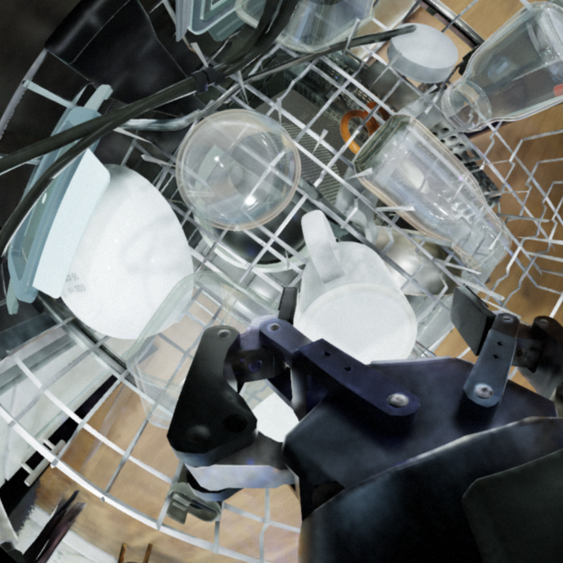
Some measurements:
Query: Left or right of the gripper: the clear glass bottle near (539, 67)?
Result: right
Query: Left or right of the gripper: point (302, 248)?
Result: left
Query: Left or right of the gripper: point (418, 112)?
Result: right
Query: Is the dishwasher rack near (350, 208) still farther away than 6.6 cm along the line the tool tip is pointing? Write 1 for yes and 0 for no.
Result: 1
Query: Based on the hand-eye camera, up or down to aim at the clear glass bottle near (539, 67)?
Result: up
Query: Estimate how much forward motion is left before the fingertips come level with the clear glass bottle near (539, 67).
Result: ~1.1 cm
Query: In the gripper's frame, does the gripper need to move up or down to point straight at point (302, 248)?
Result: down
